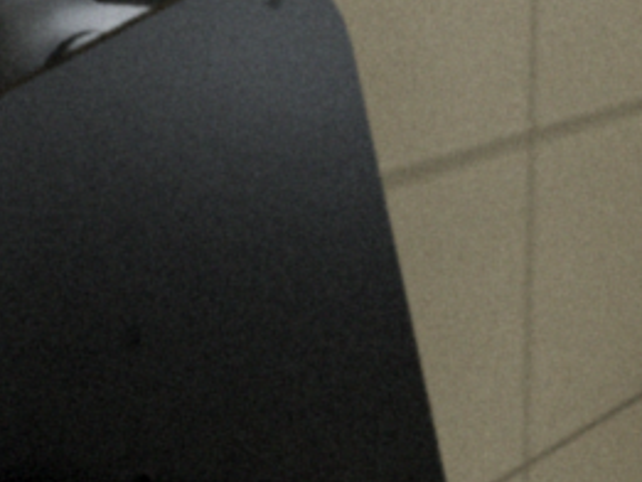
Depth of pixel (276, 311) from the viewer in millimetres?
Roughly 780 mm from the viewpoint.
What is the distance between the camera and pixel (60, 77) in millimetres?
Roughly 639 mm from the viewpoint.
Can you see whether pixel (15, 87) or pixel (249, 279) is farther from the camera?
Pixel (249, 279) is more distant.
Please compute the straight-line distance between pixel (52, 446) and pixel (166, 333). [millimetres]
About 87 mm apart.
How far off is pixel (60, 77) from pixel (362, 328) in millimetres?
It's about 286 mm.
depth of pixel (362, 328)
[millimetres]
That's 844 mm.
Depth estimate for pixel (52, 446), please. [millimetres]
The camera is 671 mm from pixel (52, 446).
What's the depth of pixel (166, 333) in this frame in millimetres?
Roughly 717 mm.
